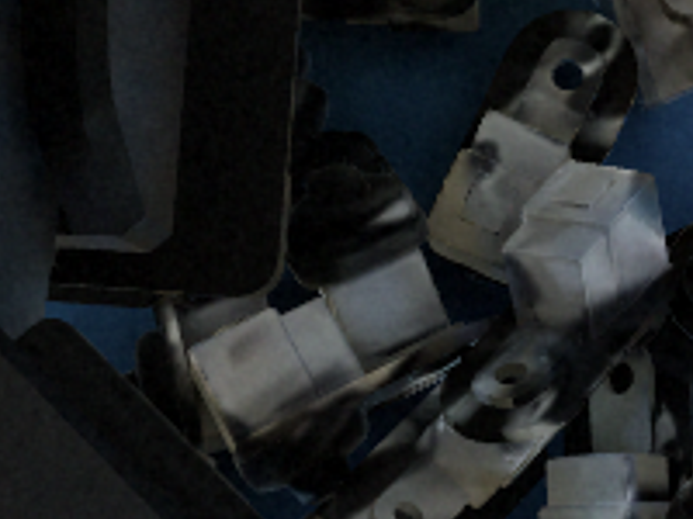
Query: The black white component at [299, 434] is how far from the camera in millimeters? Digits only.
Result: 452
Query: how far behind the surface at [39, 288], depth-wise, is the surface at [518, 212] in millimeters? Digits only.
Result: 151
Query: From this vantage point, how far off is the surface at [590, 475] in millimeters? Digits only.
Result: 456
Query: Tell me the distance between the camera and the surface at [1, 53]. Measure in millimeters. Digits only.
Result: 280
